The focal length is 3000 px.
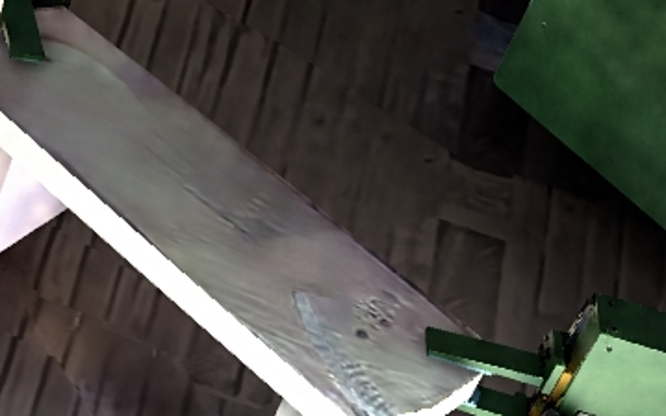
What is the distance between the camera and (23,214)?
2.063 meters

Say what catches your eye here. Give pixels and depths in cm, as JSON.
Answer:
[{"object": "low wooden bench", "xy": [184, 182], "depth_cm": 196.3}]

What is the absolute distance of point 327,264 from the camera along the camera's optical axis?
195.4 centimetres

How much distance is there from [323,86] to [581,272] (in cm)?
25.4

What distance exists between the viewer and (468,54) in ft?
8.101

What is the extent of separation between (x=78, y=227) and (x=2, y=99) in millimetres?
229

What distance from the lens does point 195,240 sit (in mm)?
1920

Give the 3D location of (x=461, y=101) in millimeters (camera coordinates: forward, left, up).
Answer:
(2422, -103, 86)

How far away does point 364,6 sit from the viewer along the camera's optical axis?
247.0 cm

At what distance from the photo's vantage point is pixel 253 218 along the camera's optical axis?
1.962m

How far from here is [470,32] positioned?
2492mm

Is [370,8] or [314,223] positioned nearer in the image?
[314,223]

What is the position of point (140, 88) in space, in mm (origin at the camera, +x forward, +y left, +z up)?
(2028, 131, 81)

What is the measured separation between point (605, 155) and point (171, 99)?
16.93 inches

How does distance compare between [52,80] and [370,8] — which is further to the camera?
[370,8]

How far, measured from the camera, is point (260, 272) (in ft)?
6.300

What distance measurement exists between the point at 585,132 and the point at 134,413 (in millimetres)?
470

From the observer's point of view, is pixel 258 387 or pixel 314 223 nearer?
pixel 314 223
